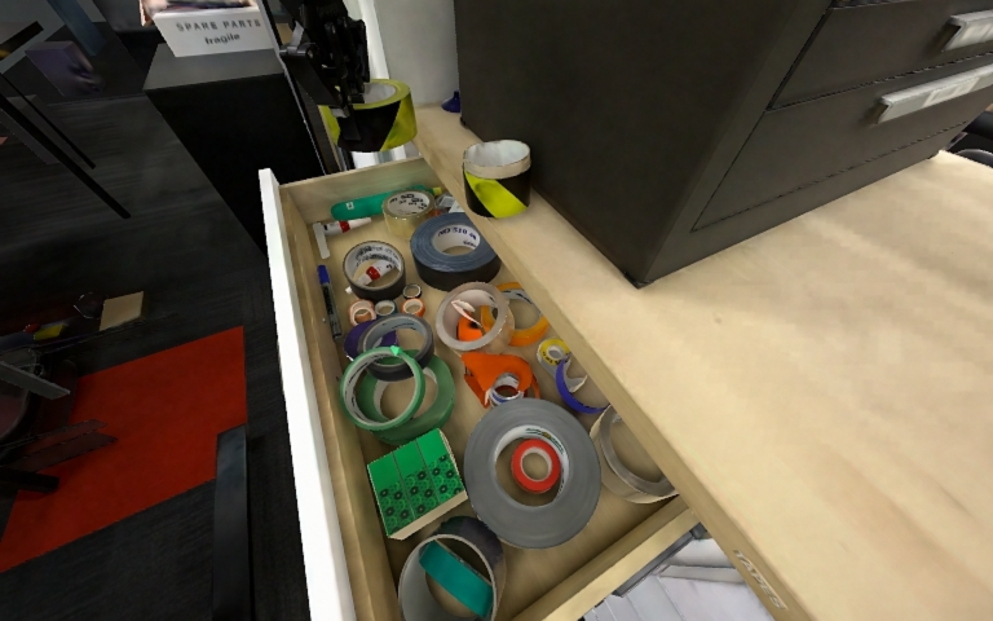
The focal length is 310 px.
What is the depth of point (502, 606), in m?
0.29
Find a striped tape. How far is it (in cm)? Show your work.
Position in the image: (499, 194)
Opposite edges: (496, 141), (496, 217)
Apparent span = 217 - 141 = 76 px
Actual span: about 9.9 cm
Depth = focal length * actual span / apparent span = 310 * 9.9 / 76 = 40.4 cm
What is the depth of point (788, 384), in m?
0.27
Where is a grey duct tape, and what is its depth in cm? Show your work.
Position in the image: (539, 520)
Opposite edges: (464, 473), (601, 473)
Apparent span = 601 - 464 = 137 px
Actual span: about 13.7 cm
Depth = focal length * actual span / apparent span = 310 * 13.7 / 137 = 31.0 cm
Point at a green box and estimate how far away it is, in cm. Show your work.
Position in the image: (401, 497)
Opposite edges: (396, 448), (434, 520)
Apparent span = sqrt((434 - 396)^2 + (520 - 448)^2) = 81 px
Actual span: about 8.1 cm
Depth = focal length * actual span / apparent span = 310 * 8.1 / 81 = 31.0 cm
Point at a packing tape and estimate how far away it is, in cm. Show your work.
Position in the image: (466, 298)
Opposite edges: (434, 321), (513, 316)
Apparent span = sqrt((513 - 434)^2 + (321 - 316)^2) = 79 px
Actual span: about 10.7 cm
Depth = focal length * actual span / apparent span = 310 * 10.7 / 79 = 42.0 cm
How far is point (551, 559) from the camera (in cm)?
31.2
